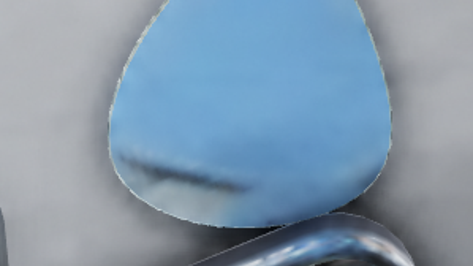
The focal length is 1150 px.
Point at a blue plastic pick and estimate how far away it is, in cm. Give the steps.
Location: (304, 130)
Opposite edges: (107, 143), (371, 38)
Apparent span = √((371 − 107)² + (143 − 38)²) = 284 px
Physical span ≈ 3.0 cm
Distance = focal length × physical span / apparent span = 1150 × 3.0 / 284 = 12.1 cm
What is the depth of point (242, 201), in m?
0.129
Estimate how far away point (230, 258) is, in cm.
13.0
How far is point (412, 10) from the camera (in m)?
0.123
